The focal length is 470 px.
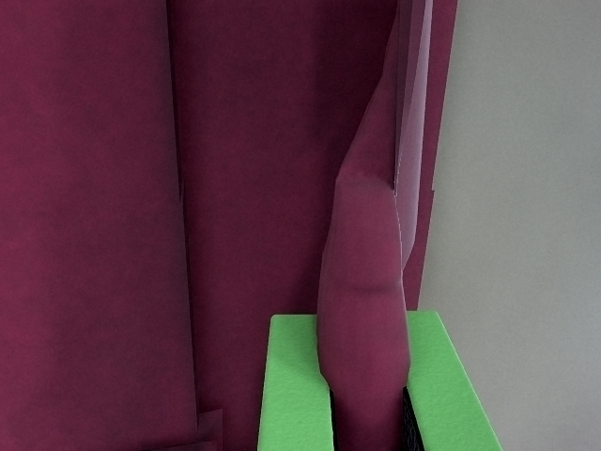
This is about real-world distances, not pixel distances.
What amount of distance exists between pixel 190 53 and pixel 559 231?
0.514ft

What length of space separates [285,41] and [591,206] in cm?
14.8

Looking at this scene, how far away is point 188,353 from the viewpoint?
128 millimetres

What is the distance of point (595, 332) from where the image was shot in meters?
0.22

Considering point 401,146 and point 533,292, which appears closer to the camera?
point 401,146

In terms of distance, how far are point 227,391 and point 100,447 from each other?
0.119ft

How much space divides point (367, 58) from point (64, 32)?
0.237ft

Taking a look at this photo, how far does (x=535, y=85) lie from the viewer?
0.16 metres

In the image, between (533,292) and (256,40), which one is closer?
(256,40)

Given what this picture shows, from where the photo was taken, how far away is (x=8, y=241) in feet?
0.34

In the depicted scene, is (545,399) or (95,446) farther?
(545,399)

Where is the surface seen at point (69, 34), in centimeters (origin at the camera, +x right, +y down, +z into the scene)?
(-4.7, -3.9, 9.7)

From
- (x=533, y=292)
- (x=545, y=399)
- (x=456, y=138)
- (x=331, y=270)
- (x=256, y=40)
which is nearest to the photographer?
(x=331, y=270)

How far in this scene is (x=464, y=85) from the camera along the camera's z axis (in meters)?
0.15

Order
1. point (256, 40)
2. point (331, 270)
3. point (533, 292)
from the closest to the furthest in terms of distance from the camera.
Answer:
point (331, 270) < point (256, 40) < point (533, 292)

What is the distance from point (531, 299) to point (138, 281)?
15.6 centimetres

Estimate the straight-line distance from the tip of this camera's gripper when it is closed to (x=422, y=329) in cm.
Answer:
1.6

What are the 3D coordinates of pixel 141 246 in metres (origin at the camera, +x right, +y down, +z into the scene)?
(-0.039, 0.005, 0.114)

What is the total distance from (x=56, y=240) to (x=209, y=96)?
4.9 cm

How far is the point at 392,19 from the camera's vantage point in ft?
0.41

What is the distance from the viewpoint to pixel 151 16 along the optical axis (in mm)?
101

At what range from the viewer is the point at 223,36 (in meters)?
0.11

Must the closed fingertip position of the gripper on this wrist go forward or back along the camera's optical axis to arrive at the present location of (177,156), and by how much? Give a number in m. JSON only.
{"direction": "forward", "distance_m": 0.034}

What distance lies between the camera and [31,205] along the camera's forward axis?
10.3 centimetres

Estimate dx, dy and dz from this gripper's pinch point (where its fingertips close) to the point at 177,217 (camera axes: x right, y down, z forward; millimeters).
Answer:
(-39, -27, 38)

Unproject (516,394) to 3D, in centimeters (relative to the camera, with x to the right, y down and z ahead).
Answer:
(9.5, 7.4, 20.8)

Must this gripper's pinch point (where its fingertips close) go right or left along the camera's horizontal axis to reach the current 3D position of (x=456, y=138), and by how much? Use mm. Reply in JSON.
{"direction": "right", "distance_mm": 43}
